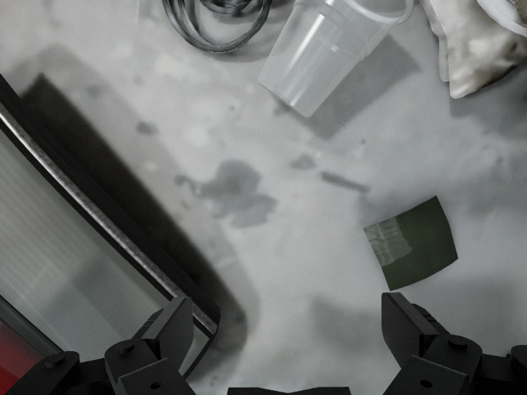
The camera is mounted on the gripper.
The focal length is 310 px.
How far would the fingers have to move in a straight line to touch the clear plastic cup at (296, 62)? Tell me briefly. Distance is 15.4 centimeters.
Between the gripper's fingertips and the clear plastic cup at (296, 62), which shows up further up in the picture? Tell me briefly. In the picture, the clear plastic cup at (296, 62) appears further up.
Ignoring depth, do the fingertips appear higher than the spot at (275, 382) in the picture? Yes.
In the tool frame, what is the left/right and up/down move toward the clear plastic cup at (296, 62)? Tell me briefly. It's 0.7 centimeters right and 13.6 centimeters up.
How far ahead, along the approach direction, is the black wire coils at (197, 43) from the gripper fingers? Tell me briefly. About 10.9 centimeters.
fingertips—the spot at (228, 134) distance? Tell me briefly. Roughly 16.3 centimeters.
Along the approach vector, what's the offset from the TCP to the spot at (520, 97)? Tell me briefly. Estimated 15.1 centimeters.
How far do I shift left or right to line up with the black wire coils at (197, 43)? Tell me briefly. Roughly 6.7 centimeters left for the black wire coils at (197, 43).
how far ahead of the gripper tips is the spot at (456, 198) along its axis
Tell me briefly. About 15.2 centimeters, forward only.
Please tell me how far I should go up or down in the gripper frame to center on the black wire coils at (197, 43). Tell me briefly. Move 16.3 centimeters up.
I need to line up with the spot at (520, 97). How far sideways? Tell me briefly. Approximately 20.9 centimeters right.
